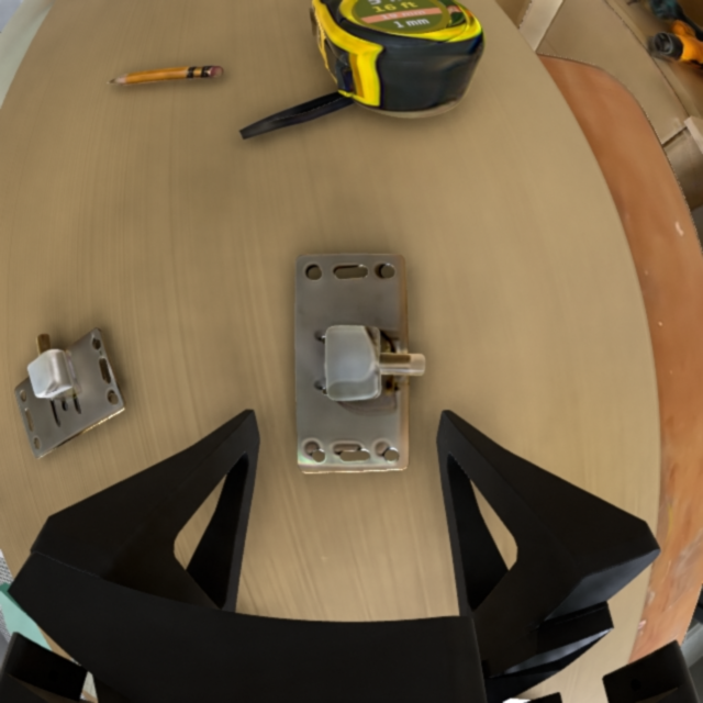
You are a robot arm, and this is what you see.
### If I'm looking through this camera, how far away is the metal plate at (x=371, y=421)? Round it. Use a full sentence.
The z-distance from the camera to the metal plate at (x=371, y=421) is 0.12 meters.

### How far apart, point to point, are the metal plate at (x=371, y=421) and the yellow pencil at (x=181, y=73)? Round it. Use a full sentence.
The straight-line distance between the metal plate at (x=371, y=421) and the yellow pencil at (x=181, y=73) is 0.19 meters.

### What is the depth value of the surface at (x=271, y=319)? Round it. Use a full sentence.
The distance from the camera to the surface at (x=271, y=319) is 0.13 meters.

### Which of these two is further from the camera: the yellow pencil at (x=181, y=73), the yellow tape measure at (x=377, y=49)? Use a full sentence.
Depth comparison of the yellow pencil at (x=181, y=73) and the yellow tape measure at (x=377, y=49): the farther is the yellow pencil.

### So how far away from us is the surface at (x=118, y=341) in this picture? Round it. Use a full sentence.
The estimated depth of the surface at (x=118, y=341) from the camera is 0.13 meters.

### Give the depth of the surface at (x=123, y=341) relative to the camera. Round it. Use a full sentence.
Measured from the camera, the surface at (x=123, y=341) is 0.13 meters away.

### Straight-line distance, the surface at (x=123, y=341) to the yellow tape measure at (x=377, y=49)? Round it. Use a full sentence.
The vector from the surface at (x=123, y=341) to the yellow tape measure at (x=377, y=49) has a length of 0.15 meters.

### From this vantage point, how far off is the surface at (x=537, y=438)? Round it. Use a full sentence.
Measured from the camera, the surface at (x=537, y=438) is 0.12 meters away.

